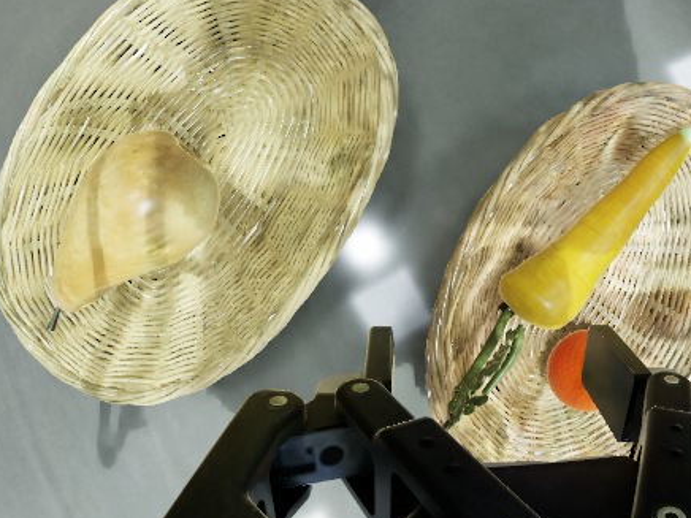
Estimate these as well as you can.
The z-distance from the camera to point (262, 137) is 10.5 inches.
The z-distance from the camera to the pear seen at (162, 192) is 8.1 inches.
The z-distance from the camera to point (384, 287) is 11.1 inches.
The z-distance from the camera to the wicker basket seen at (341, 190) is 9.2 inches.
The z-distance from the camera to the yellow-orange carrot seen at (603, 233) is 9.2 inches.
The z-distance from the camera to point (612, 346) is 5.3 inches.
